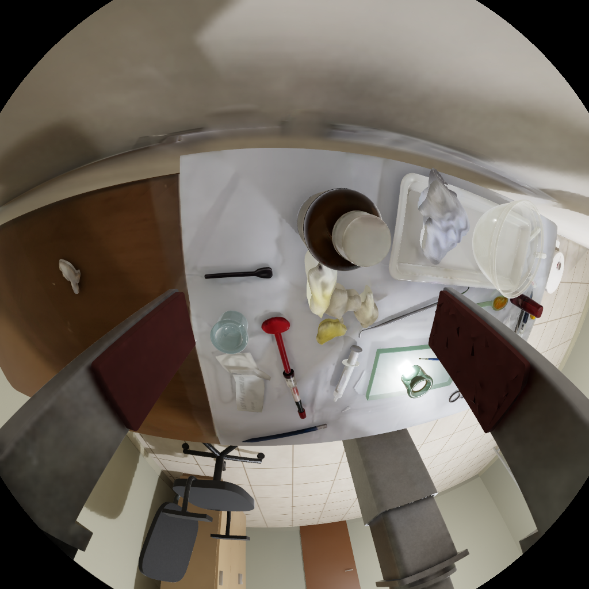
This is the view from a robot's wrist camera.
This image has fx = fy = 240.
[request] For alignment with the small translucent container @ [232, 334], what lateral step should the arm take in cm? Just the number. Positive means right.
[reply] -7.5
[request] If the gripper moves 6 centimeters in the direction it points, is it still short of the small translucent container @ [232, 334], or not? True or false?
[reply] True
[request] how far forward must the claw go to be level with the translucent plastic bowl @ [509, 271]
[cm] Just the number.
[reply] 15.4
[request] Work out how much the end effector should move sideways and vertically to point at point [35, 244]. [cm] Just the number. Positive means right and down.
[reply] (-35.8, -3.3)
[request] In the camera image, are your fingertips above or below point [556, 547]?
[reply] Above
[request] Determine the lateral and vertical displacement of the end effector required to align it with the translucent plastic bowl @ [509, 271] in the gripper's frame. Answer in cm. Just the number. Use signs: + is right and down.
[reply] (25.4, 1.5)
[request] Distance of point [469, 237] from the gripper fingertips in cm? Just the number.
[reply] 25.7
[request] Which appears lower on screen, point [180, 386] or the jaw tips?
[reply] Point [180, 386]
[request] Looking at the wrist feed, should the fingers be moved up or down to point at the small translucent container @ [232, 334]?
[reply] down
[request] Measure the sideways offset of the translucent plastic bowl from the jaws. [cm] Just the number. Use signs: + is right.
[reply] 25.4
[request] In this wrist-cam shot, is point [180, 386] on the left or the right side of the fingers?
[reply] left
